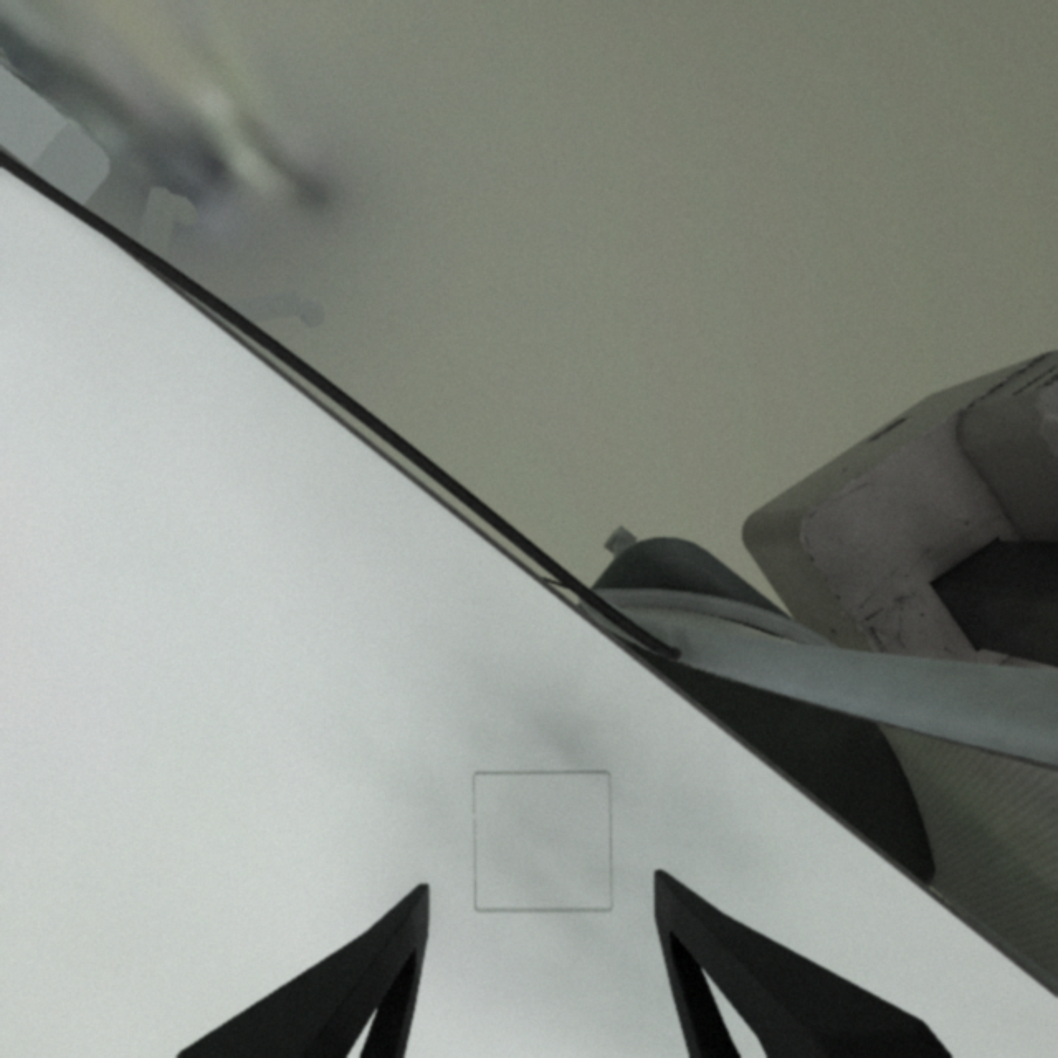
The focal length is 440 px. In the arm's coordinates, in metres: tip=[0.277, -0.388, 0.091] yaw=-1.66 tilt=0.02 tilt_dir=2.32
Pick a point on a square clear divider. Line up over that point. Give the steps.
Square clear divider: at (534, 858)
Going straight down, the gripper lands at: (540, 829)
Gap right in the picture: about -0.002 m
Gap up in the picture: about -0.010 m
Picture right, in the arm's axes = (cos(yaw), sin(yaw)) = (cos(-1.66), sin(-1.66)) = (-0.089, -0.996)
Picture up, in the arm's axes = (-sin(yaw), cos(yaw)) = (0.996, -0.089)
Move = gap right * picture right + gap up * picture up = -0.002 * (-0.089, -0.996) + (-0.010) * (0.996, -0.089) = (-0.010, 0.003) m
New position = tip + move = (0.277, -0.388) + (-0.010, 0.003) = (0.267, -0.385) m
Length of the move = sqrt((-0.010)^2 + 0.003^2) = 0.010 m
Lined up before the move (within 0.02 m)? 0.010 < 0.02, so yes
